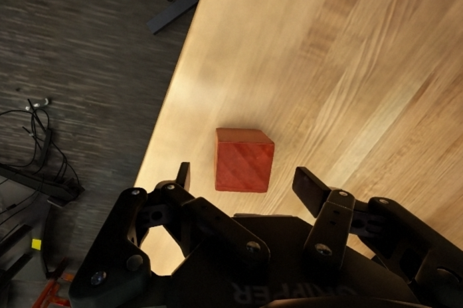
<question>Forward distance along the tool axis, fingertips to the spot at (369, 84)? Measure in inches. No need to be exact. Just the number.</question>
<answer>2</answer>
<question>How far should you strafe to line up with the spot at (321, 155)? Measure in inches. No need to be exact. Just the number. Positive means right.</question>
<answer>4</answer>
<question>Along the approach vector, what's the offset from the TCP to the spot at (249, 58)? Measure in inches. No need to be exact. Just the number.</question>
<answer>2</answer>
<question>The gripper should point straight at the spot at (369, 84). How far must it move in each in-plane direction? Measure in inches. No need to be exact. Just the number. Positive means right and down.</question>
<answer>5, -3</answer>
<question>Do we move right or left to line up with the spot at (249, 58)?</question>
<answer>right</answer>
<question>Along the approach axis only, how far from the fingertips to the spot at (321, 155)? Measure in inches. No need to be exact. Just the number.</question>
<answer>2</answer>
